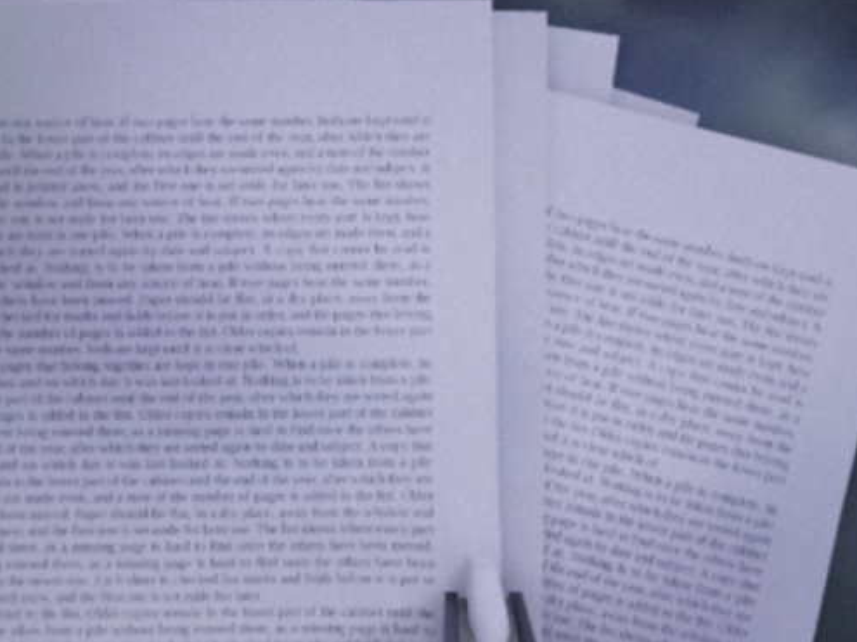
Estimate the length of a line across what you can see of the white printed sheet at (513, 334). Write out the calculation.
Actual size ≈ 1.5 cm
Endpoints: (495, 334), (545, 334)
Apparent size = 545 − 495 = 50 px
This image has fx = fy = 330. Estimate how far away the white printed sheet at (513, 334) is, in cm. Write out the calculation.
Depth = focal length × actual size / apparent size = 330 × 1.5 / 50 = 9.9 cm
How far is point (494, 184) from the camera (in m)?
0.101
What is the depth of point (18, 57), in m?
0.099
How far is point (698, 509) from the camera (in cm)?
10.2
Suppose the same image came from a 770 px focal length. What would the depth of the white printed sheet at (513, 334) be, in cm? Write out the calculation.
Depth = focal length × actual size / apparent size = 770 × 1.5 / 50 = 23.1 cm
